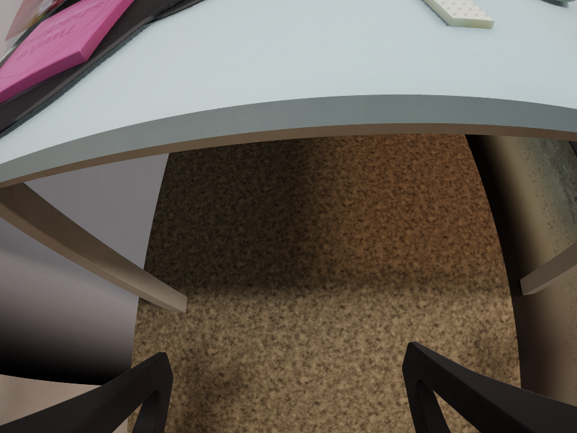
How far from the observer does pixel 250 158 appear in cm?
109.7

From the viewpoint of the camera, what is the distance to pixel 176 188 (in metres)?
1.08

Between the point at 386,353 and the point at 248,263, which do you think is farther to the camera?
the point at 248,263

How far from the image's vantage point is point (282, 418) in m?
0.69

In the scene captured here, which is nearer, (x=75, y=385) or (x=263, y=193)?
(x=75, y=385)

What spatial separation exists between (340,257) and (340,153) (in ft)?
1.23

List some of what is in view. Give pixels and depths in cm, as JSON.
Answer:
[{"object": "flat pink box", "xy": [98, 10], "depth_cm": 22.8}, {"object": "black mat", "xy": [27, 103], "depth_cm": 18.8}]

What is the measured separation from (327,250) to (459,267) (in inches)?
15.58

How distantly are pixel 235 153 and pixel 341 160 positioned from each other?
0.38 m

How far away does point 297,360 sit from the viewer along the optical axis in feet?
2.51

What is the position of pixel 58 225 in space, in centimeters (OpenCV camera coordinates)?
(-36.7, 1.2, 41.2)

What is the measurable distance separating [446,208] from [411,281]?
274 millimetres

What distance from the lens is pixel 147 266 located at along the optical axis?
0.95 meters

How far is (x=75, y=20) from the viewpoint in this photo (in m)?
0.23

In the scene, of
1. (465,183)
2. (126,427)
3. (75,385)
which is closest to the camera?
(75,385)

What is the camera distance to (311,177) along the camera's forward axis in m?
1.02

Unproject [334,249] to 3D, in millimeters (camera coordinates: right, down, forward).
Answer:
(133, 94, 899)

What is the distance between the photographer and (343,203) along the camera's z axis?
965 mm
